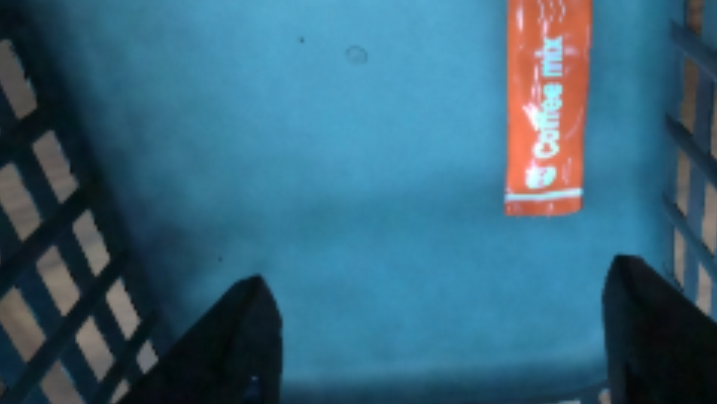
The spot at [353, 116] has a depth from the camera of 27 centimeters.
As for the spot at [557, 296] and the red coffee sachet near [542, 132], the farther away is the spot at [557, 296].
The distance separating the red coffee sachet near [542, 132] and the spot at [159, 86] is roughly 15 centimeters.
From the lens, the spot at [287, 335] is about 34 centimeters away.
